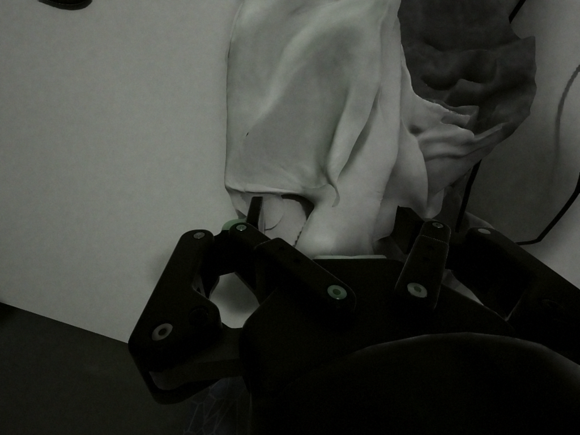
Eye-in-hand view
Question: gripper has to go right for the black cable near [566, 208]?
Answer: yes

Question: Relative to the claw's center line in the wrist camera, how far up or down is the black cable near [566, 208]? Answer in a sentence.
Answer: Shift 1 inch down to line up.

Question: Tell me whether the jaws would still fall short of the black cable near [566, 208] once pushed 2 inches along their axis.
Answer: no

